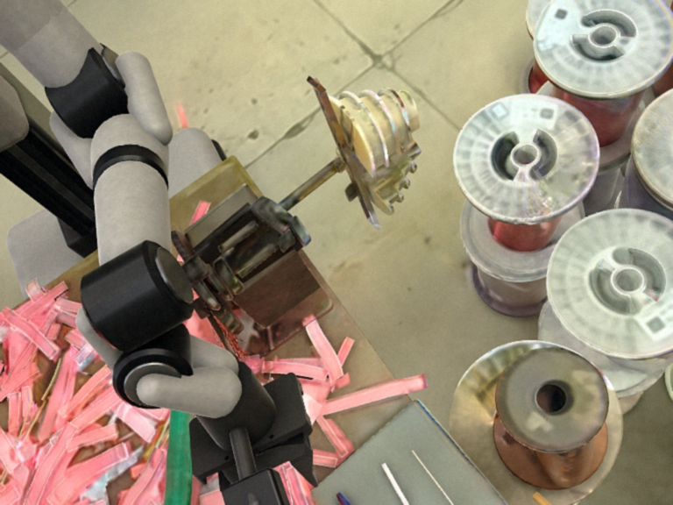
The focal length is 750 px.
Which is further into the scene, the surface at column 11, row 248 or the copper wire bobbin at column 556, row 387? It's the surface at column 11, row 248.
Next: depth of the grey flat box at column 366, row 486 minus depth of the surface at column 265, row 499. The grey flat box at column 366, row 486 is farther by 18.8 centimetres.
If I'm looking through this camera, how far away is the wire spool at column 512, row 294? Approximately 137.1 centimetres.
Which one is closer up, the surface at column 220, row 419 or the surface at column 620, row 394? I'd say the surface at column 220, row 419.
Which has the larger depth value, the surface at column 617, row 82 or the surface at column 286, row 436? The surface at column 617, row 82 lies farther out.
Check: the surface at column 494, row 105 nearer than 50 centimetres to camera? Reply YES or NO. NO
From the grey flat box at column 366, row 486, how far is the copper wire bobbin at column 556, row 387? 20.8 centimetres or so.
